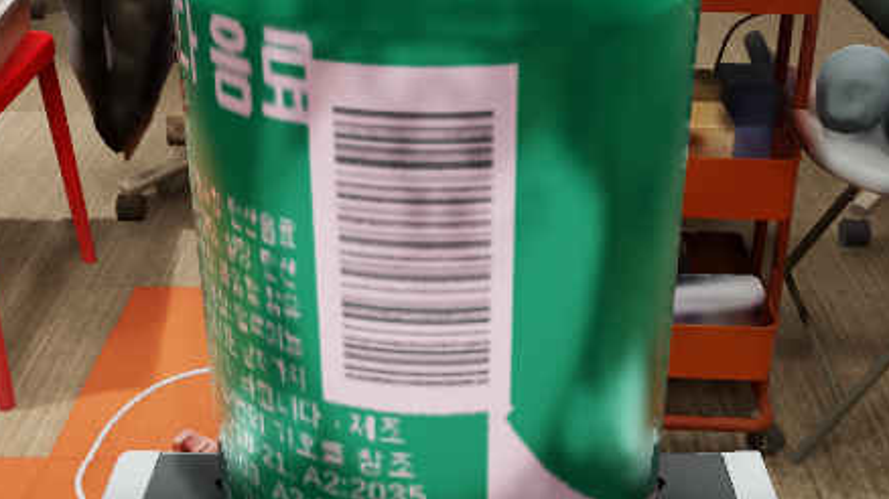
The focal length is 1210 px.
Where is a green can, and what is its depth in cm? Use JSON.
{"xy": [423, 321], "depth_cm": 10.9}
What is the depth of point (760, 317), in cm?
168.7
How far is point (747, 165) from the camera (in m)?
1.56
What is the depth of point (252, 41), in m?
0.10
